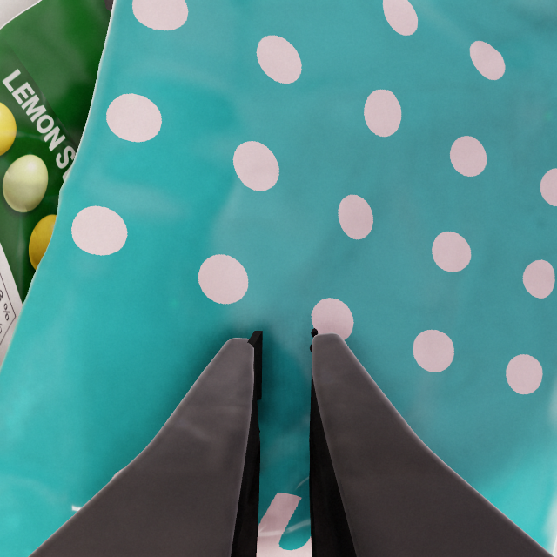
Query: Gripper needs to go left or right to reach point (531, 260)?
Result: Right.
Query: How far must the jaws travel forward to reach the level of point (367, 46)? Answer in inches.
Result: ~1.8 inches.
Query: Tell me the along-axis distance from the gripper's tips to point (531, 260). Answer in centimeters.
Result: ~3.2 centimeters.
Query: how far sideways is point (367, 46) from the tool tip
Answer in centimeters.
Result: Right: 1.6 centimeters.
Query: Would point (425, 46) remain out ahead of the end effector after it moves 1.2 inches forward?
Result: Yes.
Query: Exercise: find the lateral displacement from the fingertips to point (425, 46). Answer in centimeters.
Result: Right: 2.8 centimeters.
